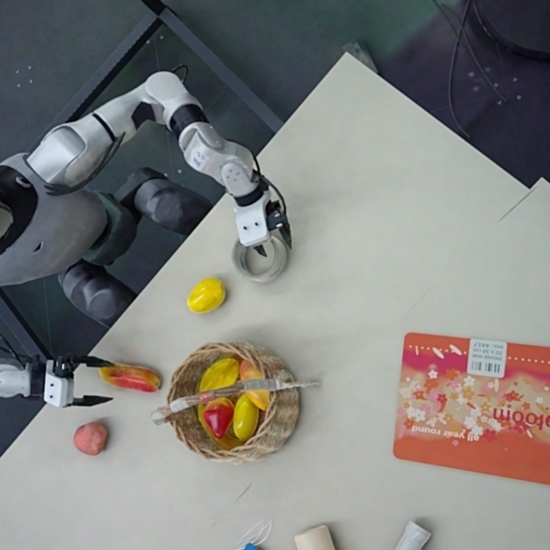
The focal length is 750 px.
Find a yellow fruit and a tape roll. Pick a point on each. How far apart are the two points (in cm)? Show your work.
Yellow fruit: at (204, 303), depth ≈ 132.3 cm
Tape roll: at (240, 263), depth ≈ 133.1 cm
Difference across the image ≈ 9.3 cm
Depth difference = 133.1 - 132.3 = 0.8 cm
Total distance = √(difference across the image² + depth difference²) = √(9.3² + 0.8²) = 9.3 cm
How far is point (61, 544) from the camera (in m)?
1.413
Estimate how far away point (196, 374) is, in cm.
133.4
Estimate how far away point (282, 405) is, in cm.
122.2
